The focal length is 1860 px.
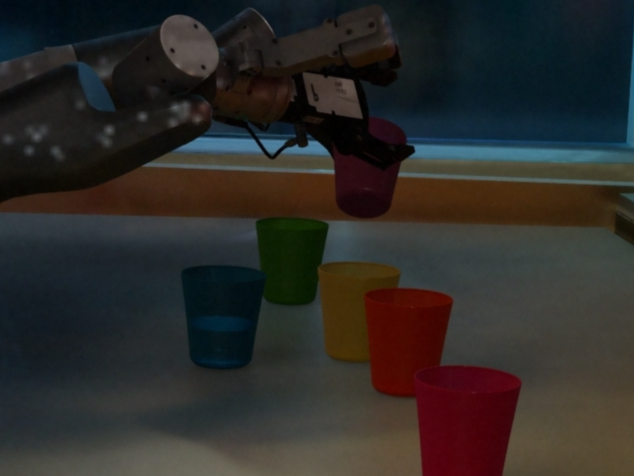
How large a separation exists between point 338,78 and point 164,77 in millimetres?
209

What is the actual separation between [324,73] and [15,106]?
0.289 meters

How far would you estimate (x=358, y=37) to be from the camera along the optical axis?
5.079ft

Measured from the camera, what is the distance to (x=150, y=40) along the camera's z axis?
152.4 centimetres

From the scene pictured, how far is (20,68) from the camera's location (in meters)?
2.060

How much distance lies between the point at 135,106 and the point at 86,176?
0.253ft

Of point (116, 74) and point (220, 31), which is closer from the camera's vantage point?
point (116, 74)

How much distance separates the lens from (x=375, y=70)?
67.60 inches

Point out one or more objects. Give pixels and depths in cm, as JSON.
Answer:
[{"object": "pink plastic cup", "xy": [456, 415], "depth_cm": 133.2}, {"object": "blue plastic cup", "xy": [218, 324], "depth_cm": 168.5}, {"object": "orange plastic cup", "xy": [413, 333], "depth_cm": 161.2}, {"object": "green plastic cup", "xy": [289, 270], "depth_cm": 197.3}]

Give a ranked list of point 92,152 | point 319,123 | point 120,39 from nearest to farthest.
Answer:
point 92,152
point 319,123
point 120,39

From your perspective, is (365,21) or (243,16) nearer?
(365,21)

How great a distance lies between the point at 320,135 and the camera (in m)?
2.028

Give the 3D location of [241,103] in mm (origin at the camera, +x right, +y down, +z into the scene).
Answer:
(-64, -114, 1583)

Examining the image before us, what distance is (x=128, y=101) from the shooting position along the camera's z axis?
1.554m

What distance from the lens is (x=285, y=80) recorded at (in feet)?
5.265

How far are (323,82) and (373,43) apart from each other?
0.122 m

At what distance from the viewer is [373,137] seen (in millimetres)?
1675

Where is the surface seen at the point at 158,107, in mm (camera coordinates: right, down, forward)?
(-129, -106, 1508)
